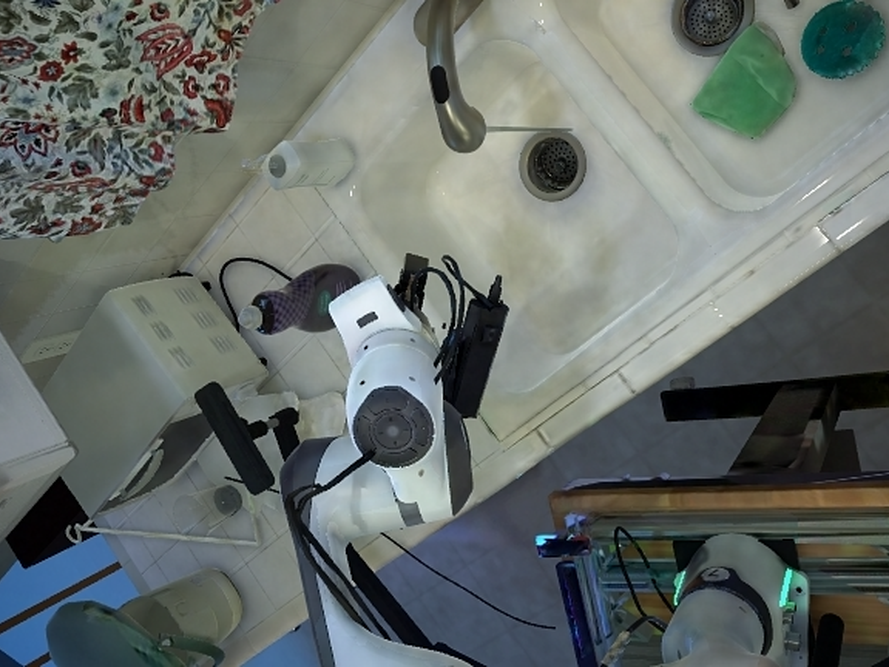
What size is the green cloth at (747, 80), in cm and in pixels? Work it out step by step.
True size ≈ 11.3 cm
Edge pixels: (720, 60), (787, 108)
Size in pixels = √((787 − 720)² + (108 − 60)²) = 82 px
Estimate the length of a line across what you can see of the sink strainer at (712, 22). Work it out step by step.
True size ≈ 8.3 cm
Edge pixels: (680, 22), (740, 22)
Size in pixels = 740 − 680 = 60 px
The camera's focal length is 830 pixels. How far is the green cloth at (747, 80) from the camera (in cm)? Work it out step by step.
Depth = focal length × true size ÷ size in pixels = 830 × 11.3 ÷ 82 = 114.4 cm
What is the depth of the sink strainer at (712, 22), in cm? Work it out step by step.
Depth = focal length × true size ÷ size in pixels = 830 × 8.3 ÷ 60 = 114.8 cm
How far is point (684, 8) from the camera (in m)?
1.180
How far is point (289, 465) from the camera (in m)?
0.776
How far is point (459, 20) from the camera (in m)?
1.126
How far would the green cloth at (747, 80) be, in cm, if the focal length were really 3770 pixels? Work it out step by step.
Depth = focal length × true size ÷ size in pixels = 3770 × 11.3 ÷ 82 = 519.5 cm
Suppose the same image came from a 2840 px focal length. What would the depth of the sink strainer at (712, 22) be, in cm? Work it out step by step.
Depth = focal length × true size ÷ size in pixels = 2840 × 8.3 ÷ 60 = 392.9 cm
